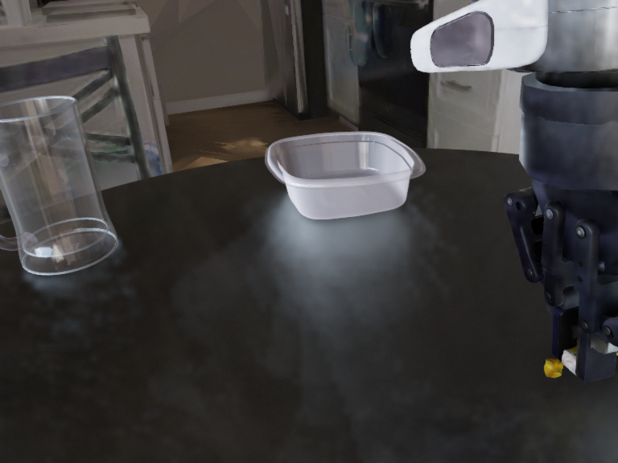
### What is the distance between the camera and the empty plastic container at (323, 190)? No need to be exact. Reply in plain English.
Along the camera's viewing axis, the empty plastic container at (323, 190) is 55 cm out.

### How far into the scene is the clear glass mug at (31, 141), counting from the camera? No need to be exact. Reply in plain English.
Seen from the camera, the clear glass mug at (31, 141) lies at a depth of 46 cm.

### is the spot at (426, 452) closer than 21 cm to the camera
no

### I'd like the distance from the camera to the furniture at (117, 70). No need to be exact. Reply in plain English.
The estimated depth of the furniture at (117, 70) from the camera is 122 cm.

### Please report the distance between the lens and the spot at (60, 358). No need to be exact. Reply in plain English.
Seen from the camera, the spot at (60, 358) lies at a depth of 40 cm.

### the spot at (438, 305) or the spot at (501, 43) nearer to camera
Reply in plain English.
Between the spot at (438, 305) and the spot at (501, 43), the one more in the foreground is the spot at (501, 43).

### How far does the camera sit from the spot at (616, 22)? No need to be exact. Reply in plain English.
From where the picture was taken, the spot at (616, 22) is about 20 cm away.

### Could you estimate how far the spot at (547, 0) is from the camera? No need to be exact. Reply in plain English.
Seen from the camera, the spot at (547, 0) lies at a depth of 21 cm.

